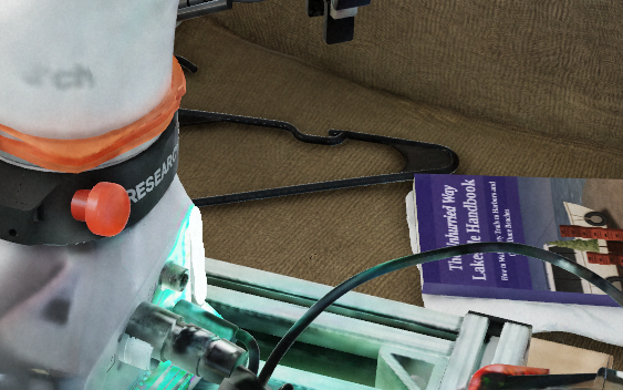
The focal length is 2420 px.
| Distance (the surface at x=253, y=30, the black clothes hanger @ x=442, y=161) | 0.24 metres |
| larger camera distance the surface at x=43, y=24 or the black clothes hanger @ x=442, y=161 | The black clothes hanger @ x=442, y=161 |
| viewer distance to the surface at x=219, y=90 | 2.05 metres |
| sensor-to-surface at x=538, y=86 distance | 2.02 metres |
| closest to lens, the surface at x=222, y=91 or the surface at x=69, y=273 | The surface at x=69, y=273 |
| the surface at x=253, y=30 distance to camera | 2.10 metres |
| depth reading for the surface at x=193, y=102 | 2.03 metres |
